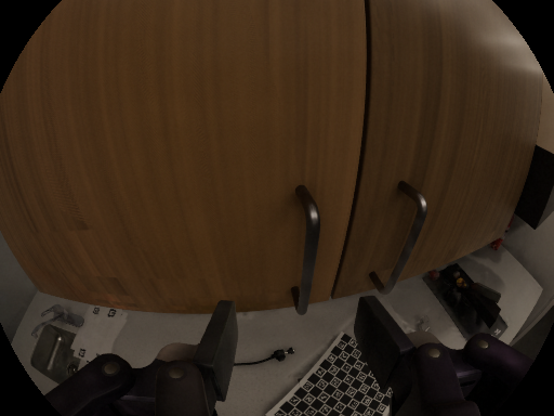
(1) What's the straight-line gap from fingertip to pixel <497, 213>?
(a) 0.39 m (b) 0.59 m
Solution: (a) 0.39 m
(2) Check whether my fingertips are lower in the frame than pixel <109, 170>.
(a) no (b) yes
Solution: (b) yes
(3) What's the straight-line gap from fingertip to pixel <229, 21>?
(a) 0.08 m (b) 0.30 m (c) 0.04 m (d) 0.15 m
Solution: (d) 0.15 m
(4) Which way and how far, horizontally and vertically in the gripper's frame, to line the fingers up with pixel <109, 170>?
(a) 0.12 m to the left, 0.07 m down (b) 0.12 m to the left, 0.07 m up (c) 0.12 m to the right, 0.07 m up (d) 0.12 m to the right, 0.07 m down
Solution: (b) 0.12 m to the left, 0.07 m up
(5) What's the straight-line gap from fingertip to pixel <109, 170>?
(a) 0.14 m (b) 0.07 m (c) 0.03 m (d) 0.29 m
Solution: (a) 0.14 m
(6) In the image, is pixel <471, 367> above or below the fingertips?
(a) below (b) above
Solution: (a) below
